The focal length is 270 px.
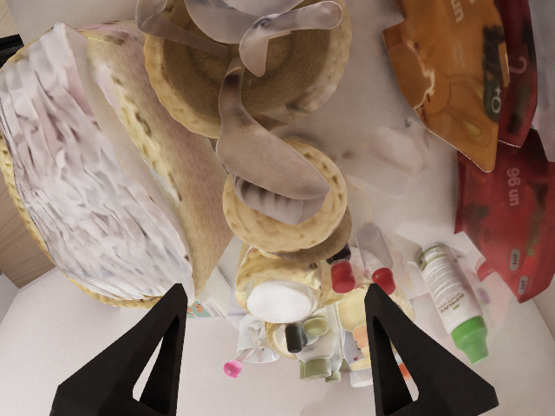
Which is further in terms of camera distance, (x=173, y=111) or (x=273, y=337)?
(x=273, y=337)

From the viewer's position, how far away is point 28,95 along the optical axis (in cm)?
9.4

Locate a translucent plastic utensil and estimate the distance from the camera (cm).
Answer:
(260, 32), 7.5 cm

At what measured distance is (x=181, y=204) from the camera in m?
0.160

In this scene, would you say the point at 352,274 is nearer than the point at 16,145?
No

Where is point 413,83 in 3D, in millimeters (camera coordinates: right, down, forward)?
(107, -98, 180)

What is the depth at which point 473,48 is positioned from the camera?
0.391 ft

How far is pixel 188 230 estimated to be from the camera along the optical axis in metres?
0.169

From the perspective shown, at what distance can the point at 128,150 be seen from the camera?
13.7cm

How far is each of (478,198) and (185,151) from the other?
293 millimetres

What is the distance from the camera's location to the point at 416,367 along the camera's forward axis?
0.070 m

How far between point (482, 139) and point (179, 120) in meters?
0.201

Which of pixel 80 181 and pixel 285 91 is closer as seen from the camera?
pixel 80 181

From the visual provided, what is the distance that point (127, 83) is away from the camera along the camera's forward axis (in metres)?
0.124

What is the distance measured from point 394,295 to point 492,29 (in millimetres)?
277

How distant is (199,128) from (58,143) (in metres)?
0.083

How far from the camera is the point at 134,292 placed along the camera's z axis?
0.205 m

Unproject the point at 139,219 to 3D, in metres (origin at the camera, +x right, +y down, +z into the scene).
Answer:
(-0.083, 0.007, 0.149)

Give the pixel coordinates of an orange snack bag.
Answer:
(449, 75)
